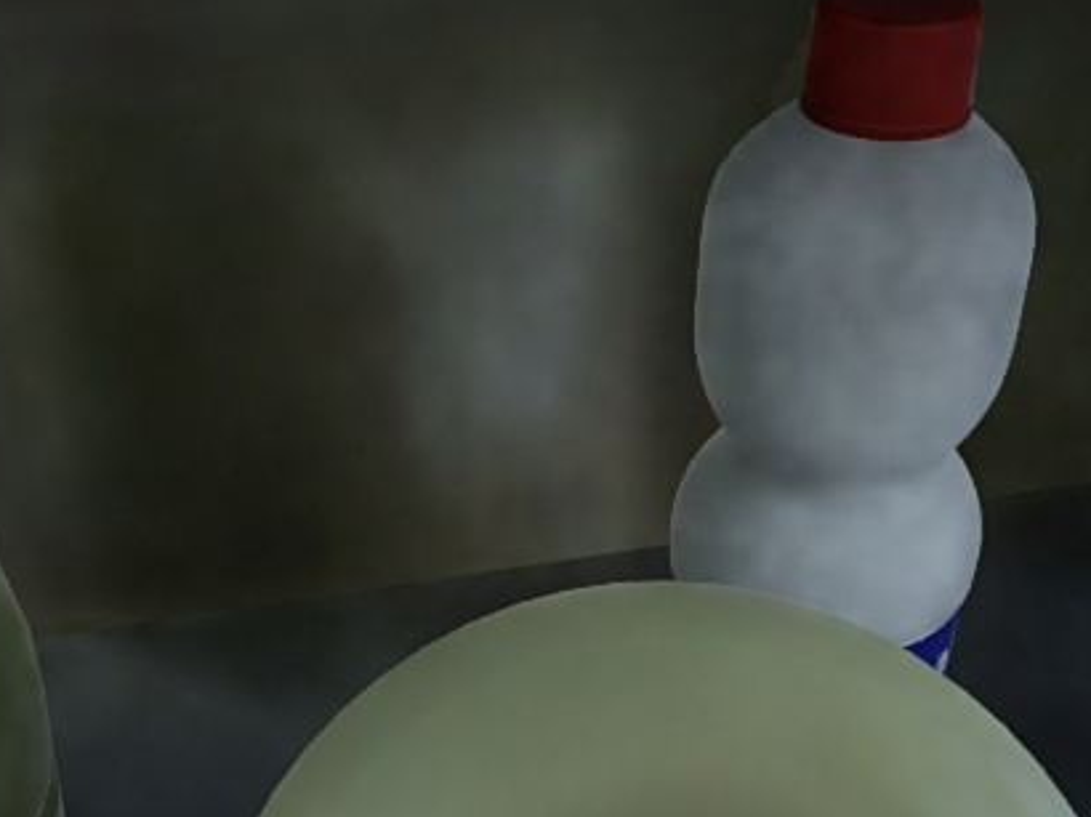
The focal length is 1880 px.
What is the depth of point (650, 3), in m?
0.49
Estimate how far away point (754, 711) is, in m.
0.13
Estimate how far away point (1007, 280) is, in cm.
35.9
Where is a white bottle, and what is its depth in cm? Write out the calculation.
Pixel: (871, 326)
Opposite edges: (694, 346), (991, 399)
Apparent span = √((991 - 694)² + (399 - 346)²) = 302 px
Physical span ≈ 6.0 cm
Depth = focal length · physical span / apparent span = 1880 · 6.0 / 302 = 37.4 cm
